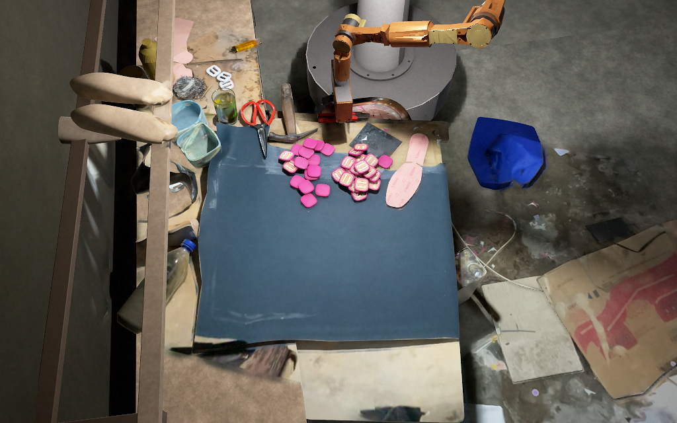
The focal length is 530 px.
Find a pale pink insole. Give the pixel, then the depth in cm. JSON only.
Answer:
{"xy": [402, 180], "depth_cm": 148.4}

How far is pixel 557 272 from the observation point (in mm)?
1884

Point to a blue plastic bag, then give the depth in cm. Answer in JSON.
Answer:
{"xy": [492, 147], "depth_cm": 205.5}

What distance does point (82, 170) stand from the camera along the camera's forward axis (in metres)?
1.19

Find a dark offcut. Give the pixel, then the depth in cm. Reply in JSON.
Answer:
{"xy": [605, 227], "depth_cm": 197.4}

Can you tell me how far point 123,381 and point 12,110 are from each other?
0.75 meters

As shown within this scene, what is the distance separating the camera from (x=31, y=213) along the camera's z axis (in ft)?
3.43

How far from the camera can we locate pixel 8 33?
106.5cm

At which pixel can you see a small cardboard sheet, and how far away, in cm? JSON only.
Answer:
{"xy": [528, 345], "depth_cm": 176.9}

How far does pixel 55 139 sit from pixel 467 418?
140.1cm

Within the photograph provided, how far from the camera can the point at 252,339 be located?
1.27m

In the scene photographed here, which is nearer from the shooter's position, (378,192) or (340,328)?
(340,328)

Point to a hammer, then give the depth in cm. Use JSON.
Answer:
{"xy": [285, 89], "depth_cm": 158.2}

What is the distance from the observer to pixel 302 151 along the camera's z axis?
4.941 feet

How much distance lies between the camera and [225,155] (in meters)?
1.49

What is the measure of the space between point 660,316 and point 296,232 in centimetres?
130.6

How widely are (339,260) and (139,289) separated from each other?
49.3cm

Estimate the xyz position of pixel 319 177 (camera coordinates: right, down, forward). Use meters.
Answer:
(-0.053, -0.095, 1.487)

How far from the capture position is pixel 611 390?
66.82 inches

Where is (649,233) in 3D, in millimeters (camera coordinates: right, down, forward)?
(1143, 81, 1949)

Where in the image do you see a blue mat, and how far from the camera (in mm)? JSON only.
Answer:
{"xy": [324, 289], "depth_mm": 1333}

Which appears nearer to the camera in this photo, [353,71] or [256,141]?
[256,141]

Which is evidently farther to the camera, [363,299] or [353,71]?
[353,71]
